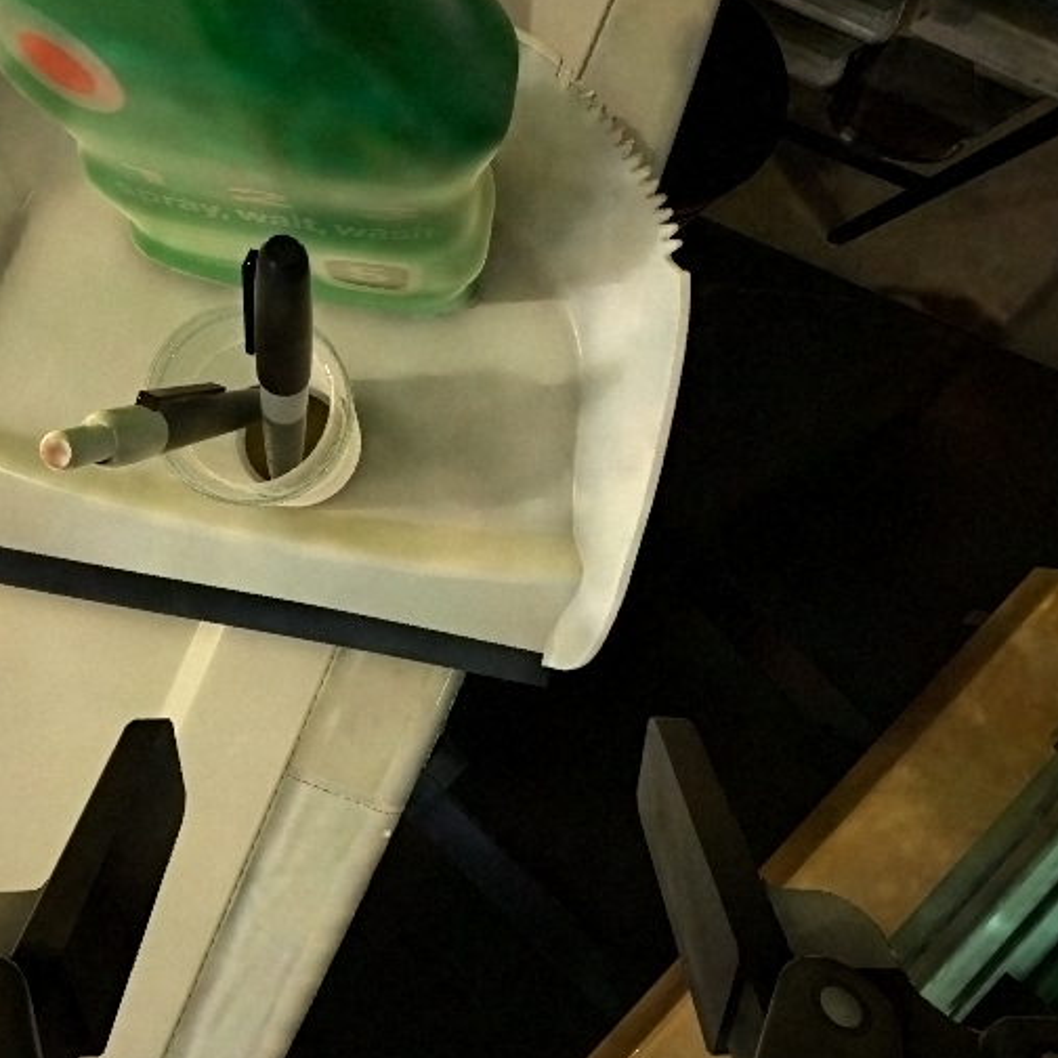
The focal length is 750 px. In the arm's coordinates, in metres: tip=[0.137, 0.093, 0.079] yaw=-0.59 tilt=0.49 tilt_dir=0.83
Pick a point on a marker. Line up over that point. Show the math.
Marker: at (286, 437)
Going straight down, the gripper lands at: (394, 604)
Offset right in the image ≈ -0.029 m
Offset up in the image ≈ 0.053 m
Image right, in the arm's axes = (cos(yaw), sin(yaw)) = (cos(-0.59), sin(-0.59)) = (0.831, -0.556)
Image up, in the arm's axes = (-sin(yaw), cos(yaw)) = (0.556, 0.831)
Move = offset right * image right + offset up * image up = -0.029 * (0.831, -0.556) + 0.053 * (0.556, 0.831) = (0.005, 0.060) m
New position = tip + move = (0.137, 0.093) + (0.005, 0.060) = (0.142, 0.153) m
Length of the move = sqrt(0.005^2 + 0.060^2) = 0.060 m
Already lined up (within 0.02 m)? 0.060 >= 0.02, so no
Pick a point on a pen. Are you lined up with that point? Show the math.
Pen: at (150, 414)
Going straight down, the gripper lands at: (394, 604)
Offset right in the image ≈ -0.048 m
Offset up in the image ≈ 0.053 m
Image right, in the arm's axes = (cos(yaw), sin(yaw)) = (cos(-0.59), sin(-0.59)) = (0.831, -0.556)
Image up, in the arm's axes = (-sin(yaw), cos(yaw)) = (0.556, 0.831)
Move = offset right * image right + offset up * image up = -0.048 * (0.831, -0.556) + 0.053 * (0.556, 0.831) = (-0.010, 0.071) m
New position = tip + move = (0.137, 0.093) + (-0.010, 0.071) = (0.127, 0.164) m
Length of the move = sqrt((-0.010)^2 + 0.071^2) = 0.072 m
Lined up (within 0.02 m)? 0.072 >= 0.02, so no
